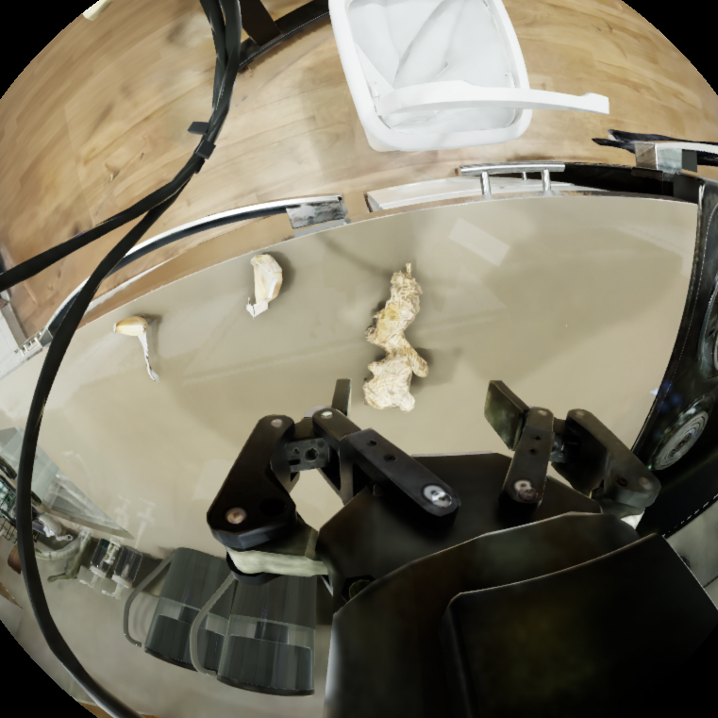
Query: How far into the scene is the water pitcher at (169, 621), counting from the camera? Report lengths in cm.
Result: Estimated at 33.0 cm.
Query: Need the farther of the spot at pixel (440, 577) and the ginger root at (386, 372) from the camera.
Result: Looks like the ginger root at (386, 372).
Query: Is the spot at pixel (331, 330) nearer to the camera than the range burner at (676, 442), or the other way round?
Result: Should be the spot at pixel (331, 330).
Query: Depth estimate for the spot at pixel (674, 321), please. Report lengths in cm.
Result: The camera is 19.8 cm from the spot at pixel (674, 321).
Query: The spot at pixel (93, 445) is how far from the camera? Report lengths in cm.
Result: That's 30.7 cm.
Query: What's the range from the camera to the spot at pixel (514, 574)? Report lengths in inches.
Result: Somewhere near 1.2 in.
